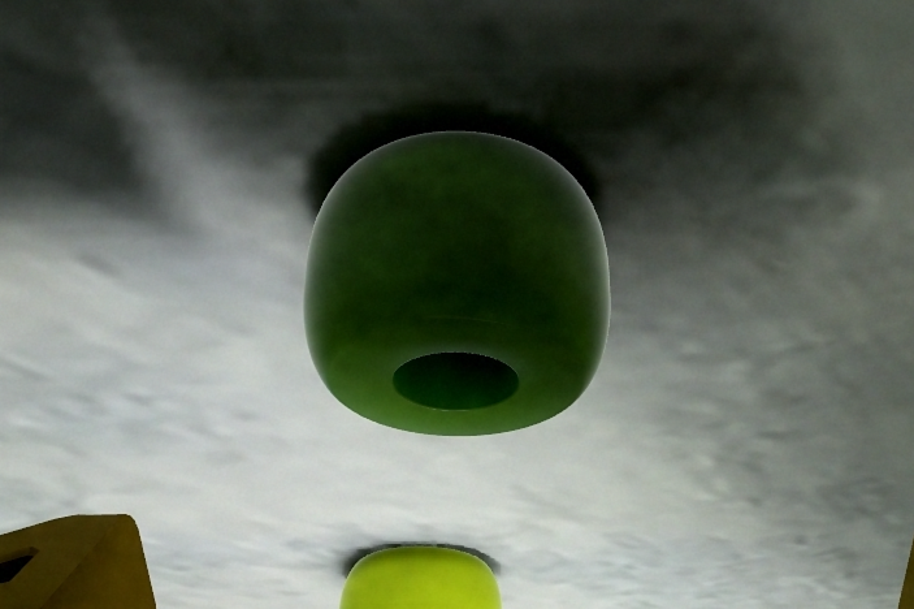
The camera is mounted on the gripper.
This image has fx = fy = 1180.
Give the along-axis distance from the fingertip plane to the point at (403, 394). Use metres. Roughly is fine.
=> 0.02 m.
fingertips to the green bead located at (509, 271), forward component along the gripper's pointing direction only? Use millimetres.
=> 15 mm.
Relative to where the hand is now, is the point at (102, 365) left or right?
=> Left.
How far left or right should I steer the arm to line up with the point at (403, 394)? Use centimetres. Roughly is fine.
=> 1 cm left.
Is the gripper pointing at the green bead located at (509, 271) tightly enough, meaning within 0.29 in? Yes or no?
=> No.
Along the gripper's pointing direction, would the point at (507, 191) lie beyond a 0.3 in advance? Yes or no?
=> Yes.
